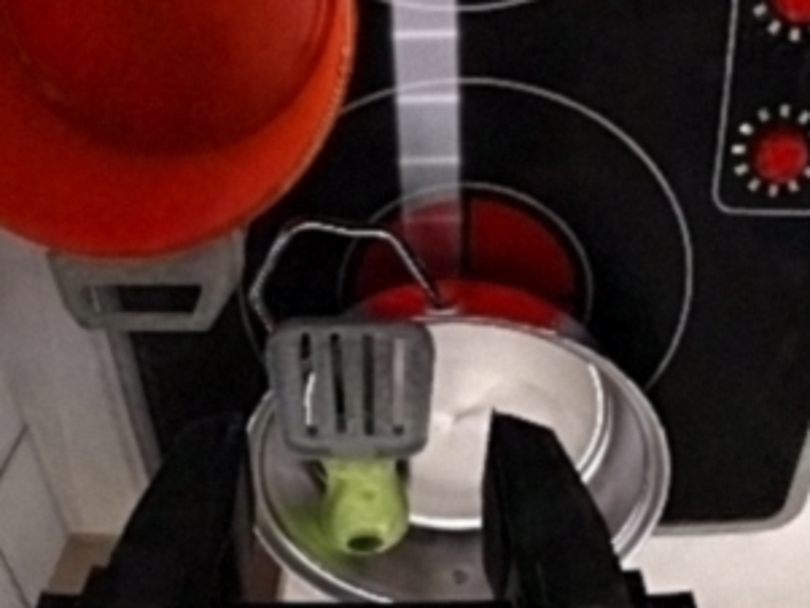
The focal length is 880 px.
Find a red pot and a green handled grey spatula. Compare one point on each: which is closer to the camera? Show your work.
Red pot: at (68, 17), depth: about 16.3 cm
Green handled grey spatula: at (364, 482), depth: about 20.3 cm
Compare the depths: 16.3 < 20.3
Answer: red pot
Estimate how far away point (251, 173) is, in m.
0.157
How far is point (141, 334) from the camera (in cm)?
21.5
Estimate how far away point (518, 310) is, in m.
0.184
